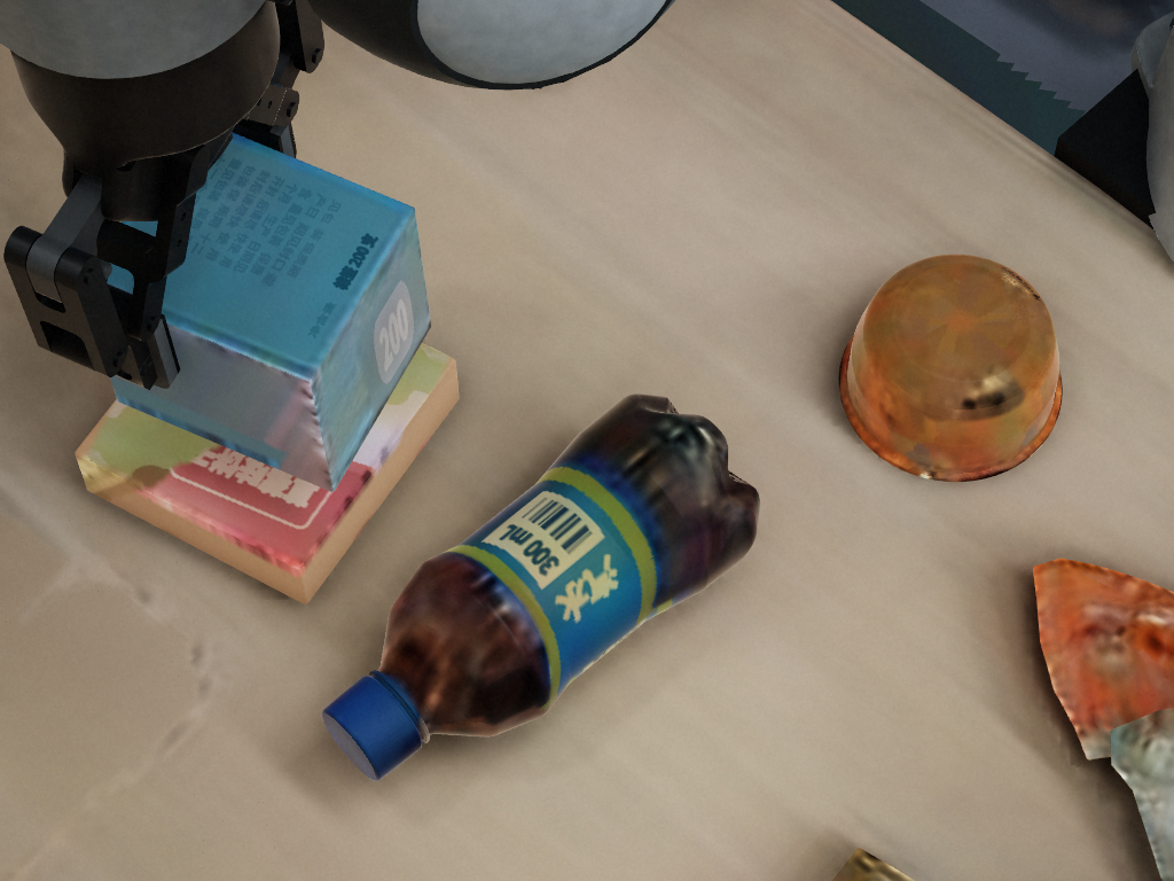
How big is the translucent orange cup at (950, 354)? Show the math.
Actual size ≈ 7.9 cm
Edge pixels: (950, 254), (950, 481)
Apparent size = 481 - 254 = 227 px
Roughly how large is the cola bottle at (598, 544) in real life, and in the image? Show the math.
Actual size ≈ 13.6 cm
Edge pixels: (400, 703), (726, 443)
Apparent size = sqrt((726 - 400)^2 + (703 - 443)^2) = 417 px
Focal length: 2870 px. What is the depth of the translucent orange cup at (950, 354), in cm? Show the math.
Depth = focal length * actual size / apparent size = 2870 * 7.9 / 227 = 99.9 cm
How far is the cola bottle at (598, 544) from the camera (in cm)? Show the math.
Depth = focal length * actual size / apparent size = 2870 * 13.6 / 417 = 93.6 cm
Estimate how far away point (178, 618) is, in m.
0.98
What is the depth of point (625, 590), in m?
0.93
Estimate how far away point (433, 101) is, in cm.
108.3
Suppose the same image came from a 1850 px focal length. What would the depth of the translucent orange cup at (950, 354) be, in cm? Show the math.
Depth = focal length * actual size / apparent size = 1850 * 7.9 / 227 = 64.4 cm
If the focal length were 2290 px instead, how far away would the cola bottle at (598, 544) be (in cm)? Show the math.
Depth = focal length * actual size / apparent size = 2290 * 13.6 / 417 = 74.7 cm
